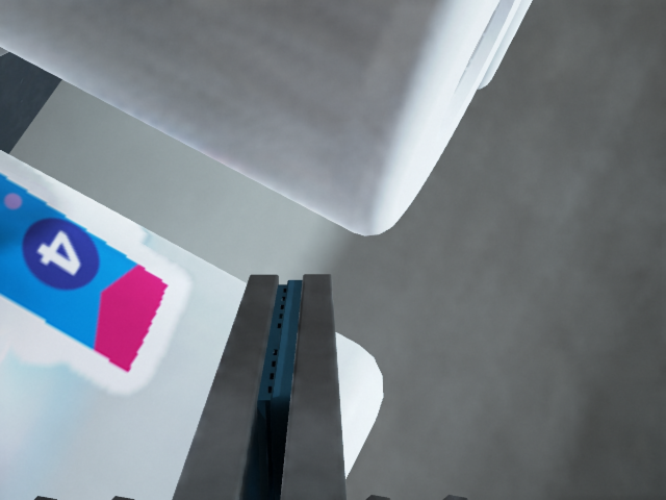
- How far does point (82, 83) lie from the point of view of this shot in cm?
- 19.5cm
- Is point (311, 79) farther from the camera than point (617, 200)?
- no
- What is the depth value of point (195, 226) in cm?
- 69.5cm
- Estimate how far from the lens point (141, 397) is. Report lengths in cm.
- 24.5cm
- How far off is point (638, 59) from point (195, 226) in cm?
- 46.3cm
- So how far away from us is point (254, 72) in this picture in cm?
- 15.8cm
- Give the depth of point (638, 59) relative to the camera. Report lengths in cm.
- 74.4cm
